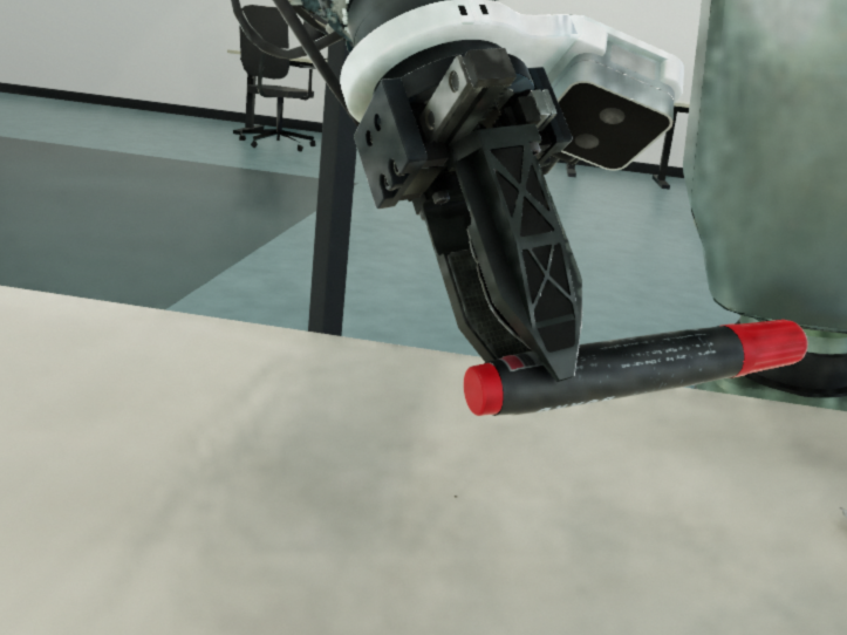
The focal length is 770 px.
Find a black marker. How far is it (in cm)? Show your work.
Location: (688, 364)
Endpoints: (599, 342), (607, 400)
Span in pixels = √((607 - 599)² + (400 - 342)²) = 59 px
Actual span ≈ 1.8 cm
Depth = focal length · actual span / span in pixels = 770 · 1.8 / 59 = 23.5 cm
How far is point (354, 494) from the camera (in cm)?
29.1
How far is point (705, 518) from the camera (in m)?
0.303
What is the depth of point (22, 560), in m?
0.237
